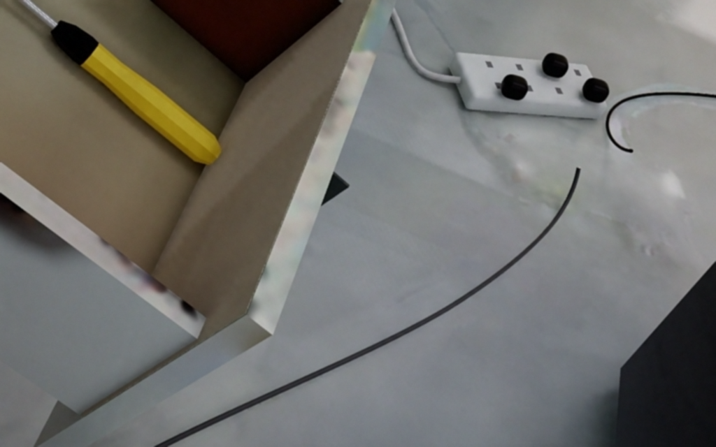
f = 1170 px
**Along the viewing direction, how far away is the point at (x=166, y=79)?
(1) 72.5 cm
(2) 15.1 cm
(3) 6.9 cm
(4) 33.1 cm**
1

**Along the viewing direction, how far away is the white power strip at (x=482, y=79)?
(1) 101.1 cm
(2) 151.2 cm**
2

**Along the viewing direction, how far away is the yellow handled screwdriver at (x=148, y=105)?
(1) 105.5 cm
(2) 44.3 cm
(3) 68.4 cm**
3

**Along the viewing direction, how far away is the point at (x=314, y=49)?
(1) 69.4 cm
(2) 33.4 cm**
1

**Along the viewing direction, how far away is the point at (x=532, y=104)?
(1) 309.2 cm
(2) 75.4 cm
(3) 152.7 cm**
3

**Along the viewing direction, how far away is the point at (x=620, y=429)?
(1) 117.1 cm
(2) 561.4 cm
(3) 256.4 cm**
1

**How far away does the point at (x=211, y=345) sit from the point where this was shot?
(1) 18.6 cm
(2) 30.9 cm
(3) 51.2 cm**
3

**Estimate the distance from the camera to the point at (x=34, y=46).
(1) 66.3 cm
(2) 27.3 cm
(3) 42.6 cm
(4) 103.4 cm**
1

